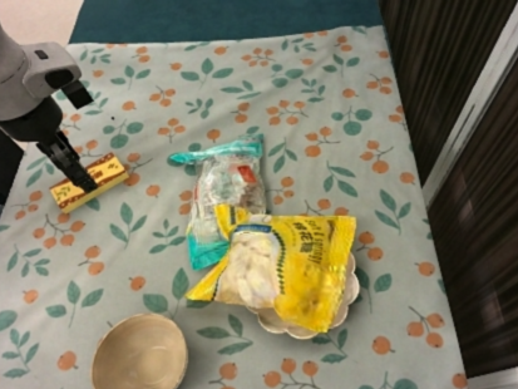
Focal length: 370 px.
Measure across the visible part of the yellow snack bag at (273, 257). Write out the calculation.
Physical size ≈ 14.5 cm
Edge pixels: (260, 308), (284, 215)
Apparent size = √((284 − 260)² + (308 − 215)²) = 96 px
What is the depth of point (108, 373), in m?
0.48
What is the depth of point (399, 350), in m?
0.51
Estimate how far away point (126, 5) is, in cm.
90.4
